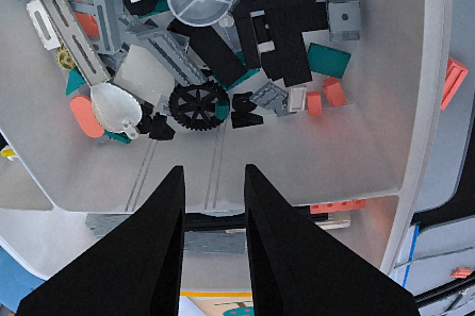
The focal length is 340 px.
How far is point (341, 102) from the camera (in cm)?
18.9
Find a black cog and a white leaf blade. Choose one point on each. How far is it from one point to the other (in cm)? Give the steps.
Black cog: pixel (182, 93), depth: about 19.9 cm
White leaf blade: pixel (113, 107), depth: about 21.5 cm
Offset in the image plane: about 4.7 cm
Depth offset = 21.5 - 19.9 = 1.6 cm
Distance = sqrt(offset in the image plane^2 + depth offset^2) = sqrt(4.7^2 + 1.6^2) = 5.0 cm
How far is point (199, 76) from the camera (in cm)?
18.4
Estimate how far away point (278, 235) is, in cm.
6.6
